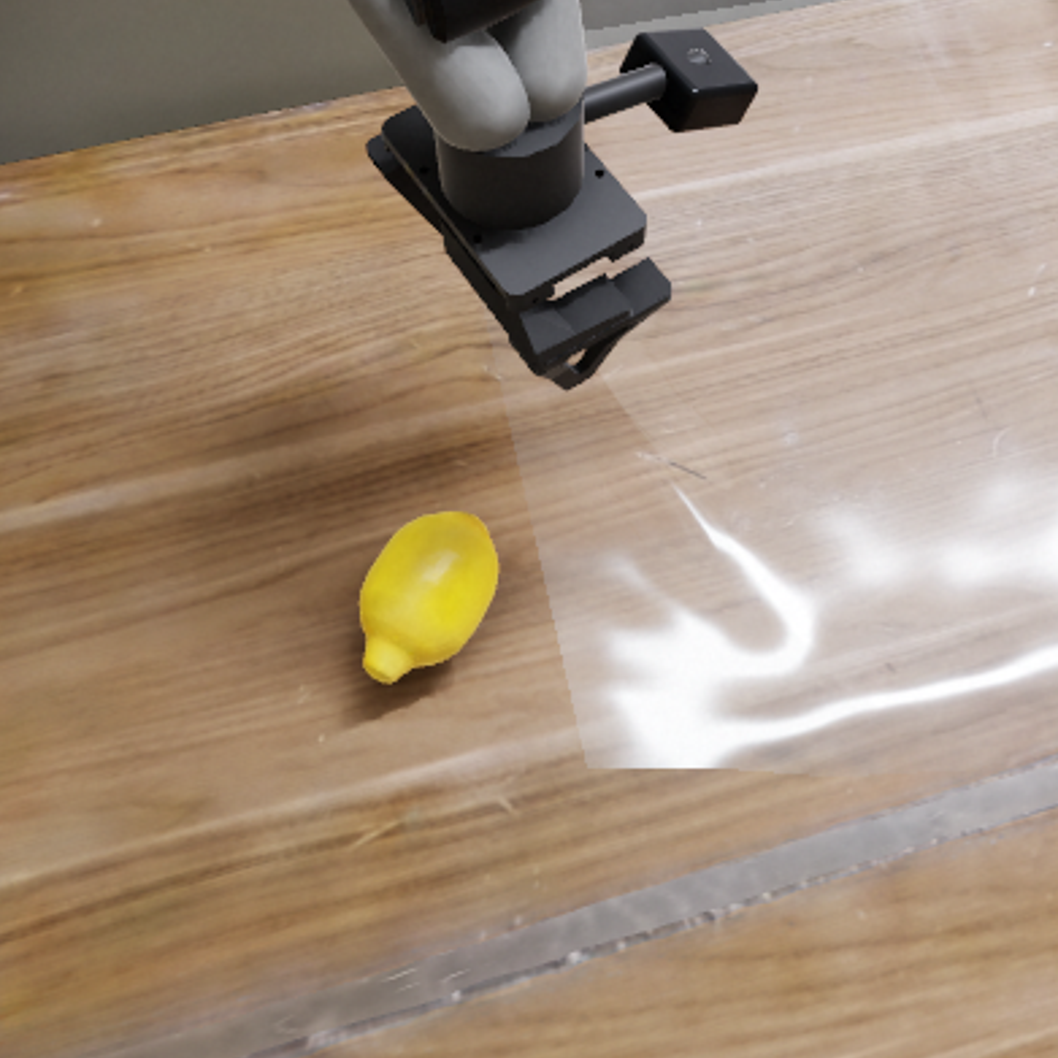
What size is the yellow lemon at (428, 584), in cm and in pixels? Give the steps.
Actual size ≈ 6.8 cm
Edge pixels: (428, 514), (428, 664)
Size in the image = 664 - 514 = 150 px
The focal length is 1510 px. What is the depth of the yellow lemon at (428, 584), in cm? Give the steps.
Distance from the camera = focal length × actual size / size in the image = 1510 × 6.8 / 150 = 68.5 cm
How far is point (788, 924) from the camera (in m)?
0.659
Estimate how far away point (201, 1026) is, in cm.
63.3
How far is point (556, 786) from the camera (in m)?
0.687
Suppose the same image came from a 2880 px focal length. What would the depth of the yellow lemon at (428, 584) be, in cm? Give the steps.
Distance from the camera = focal length × actual size / size in the image = 2880 × 6.8 / 150 = 130.6 cm
